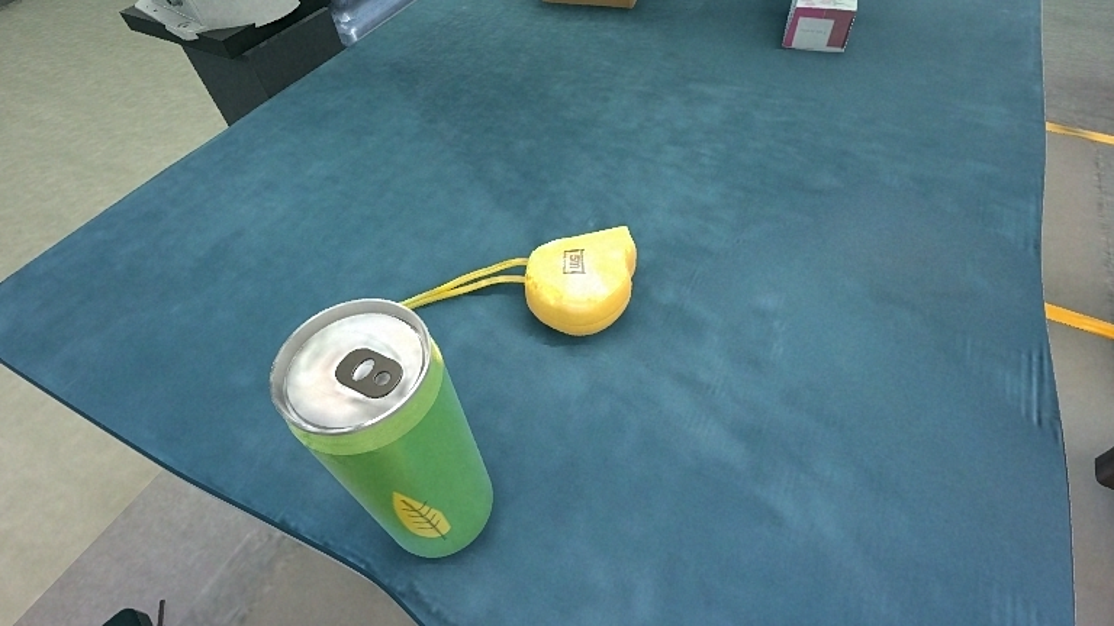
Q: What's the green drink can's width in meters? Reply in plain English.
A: Probably around 0.053 metres.
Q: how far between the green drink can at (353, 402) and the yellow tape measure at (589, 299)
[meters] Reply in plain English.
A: Approximately 0.189 metres.
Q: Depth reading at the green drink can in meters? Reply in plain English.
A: 0.187 metres or so.
